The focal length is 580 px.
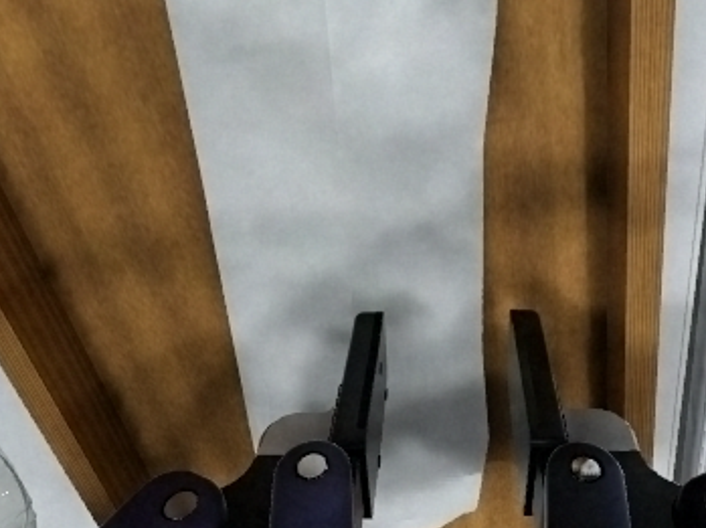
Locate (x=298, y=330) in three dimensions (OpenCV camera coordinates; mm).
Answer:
(-12, 16, 153)

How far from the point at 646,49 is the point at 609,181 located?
35 mm

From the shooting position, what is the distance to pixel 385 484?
0.573 ft

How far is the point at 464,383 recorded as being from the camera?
6.28 inches

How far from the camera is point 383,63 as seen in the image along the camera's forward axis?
0.113 meters

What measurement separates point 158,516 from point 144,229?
0.266 ft

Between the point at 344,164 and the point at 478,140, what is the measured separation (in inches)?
1.16

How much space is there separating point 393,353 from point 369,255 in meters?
0.030

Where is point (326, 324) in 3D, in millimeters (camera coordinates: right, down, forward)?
(-5, 15, 148)

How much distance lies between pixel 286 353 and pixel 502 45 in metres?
0.094

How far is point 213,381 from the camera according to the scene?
17.7 centimetres

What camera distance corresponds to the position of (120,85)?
13.6 cm

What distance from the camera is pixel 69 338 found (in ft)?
0.562

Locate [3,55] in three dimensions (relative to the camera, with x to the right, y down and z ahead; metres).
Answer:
(-0.073, -0.046, 0.136)

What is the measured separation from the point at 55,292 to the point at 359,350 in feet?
0.303

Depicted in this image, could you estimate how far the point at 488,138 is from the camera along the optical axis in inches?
5.07

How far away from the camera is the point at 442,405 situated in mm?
162

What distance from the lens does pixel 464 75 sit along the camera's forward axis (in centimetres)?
11.5
